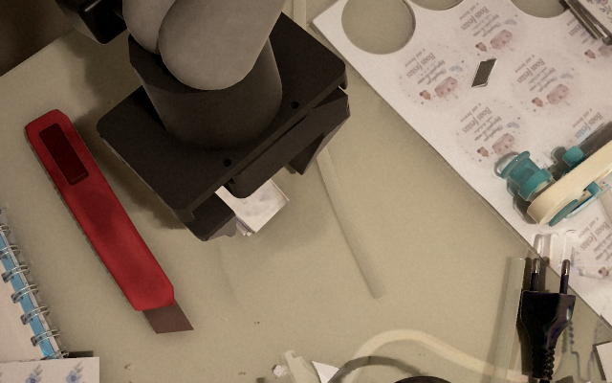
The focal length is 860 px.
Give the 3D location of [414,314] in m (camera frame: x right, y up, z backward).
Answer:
(0.060, -0.068, -0.476)

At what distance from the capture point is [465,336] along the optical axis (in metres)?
0.47

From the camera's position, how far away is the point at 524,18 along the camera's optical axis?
0.53 meters

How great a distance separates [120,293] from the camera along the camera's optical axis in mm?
469

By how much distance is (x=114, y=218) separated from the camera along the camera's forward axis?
0.47 m

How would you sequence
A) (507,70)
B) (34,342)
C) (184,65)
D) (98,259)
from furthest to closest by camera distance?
(507,70)
(98,259)
(34,342)
(184,65)

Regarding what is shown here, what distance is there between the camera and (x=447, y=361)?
0.47 meters

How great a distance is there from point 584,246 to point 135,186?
25.9 cm

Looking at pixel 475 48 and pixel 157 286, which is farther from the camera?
pixel 475 48

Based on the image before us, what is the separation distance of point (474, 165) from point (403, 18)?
103 millimetres

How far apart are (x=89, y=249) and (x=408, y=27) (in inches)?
9.17

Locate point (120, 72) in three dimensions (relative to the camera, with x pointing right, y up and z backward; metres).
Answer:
(-0.110, 0.071, -0.507)

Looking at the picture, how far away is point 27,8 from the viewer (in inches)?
53.53

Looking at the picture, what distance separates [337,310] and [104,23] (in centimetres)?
19.6

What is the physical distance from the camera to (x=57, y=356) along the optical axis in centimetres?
44.7

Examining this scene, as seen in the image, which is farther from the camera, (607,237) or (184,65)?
(607,237)

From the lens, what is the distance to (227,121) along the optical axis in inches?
13.98

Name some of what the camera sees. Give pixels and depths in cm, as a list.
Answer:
- cream circle cutter [551,204]: 46.6 cm
- red craft knife [70,160]: 46.9 cm
- glue stick [371,280]: 47.0 cm
- small dark grey parallelogram [486,65]: 51.7 cm
